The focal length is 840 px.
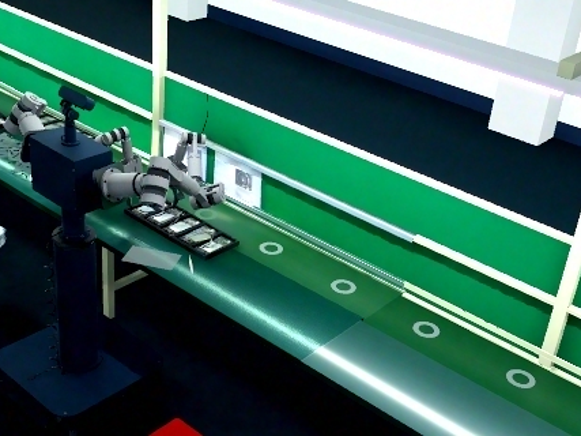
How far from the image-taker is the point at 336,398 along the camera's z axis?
12.362 feet

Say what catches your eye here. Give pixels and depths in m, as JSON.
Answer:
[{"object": "pale flat bag", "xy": [139, 254], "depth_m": 3.311}, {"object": "disassembled phone", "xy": [208, 248], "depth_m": 3.365}]

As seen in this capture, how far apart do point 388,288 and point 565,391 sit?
0.775 meters

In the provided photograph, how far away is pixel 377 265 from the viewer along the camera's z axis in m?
3.314

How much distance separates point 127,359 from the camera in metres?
3.472

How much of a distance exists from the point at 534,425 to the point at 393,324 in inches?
24.96

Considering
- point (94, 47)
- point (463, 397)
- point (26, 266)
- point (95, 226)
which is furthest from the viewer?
point (26, 266)

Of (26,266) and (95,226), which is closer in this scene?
(95,226)

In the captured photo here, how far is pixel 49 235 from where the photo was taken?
478.0 cm

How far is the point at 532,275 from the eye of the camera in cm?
286.7

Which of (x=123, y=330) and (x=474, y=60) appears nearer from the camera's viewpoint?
(x=474, y=60)

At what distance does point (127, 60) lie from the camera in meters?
3.932

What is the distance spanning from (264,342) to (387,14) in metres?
1.197

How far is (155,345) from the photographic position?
3.987 metres

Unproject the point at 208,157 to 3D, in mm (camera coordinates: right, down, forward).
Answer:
(-367, -272, 3771)

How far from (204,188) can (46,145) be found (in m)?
0.595

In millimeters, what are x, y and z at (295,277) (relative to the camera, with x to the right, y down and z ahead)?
(21, 232, 3284)

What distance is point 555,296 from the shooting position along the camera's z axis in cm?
283.3
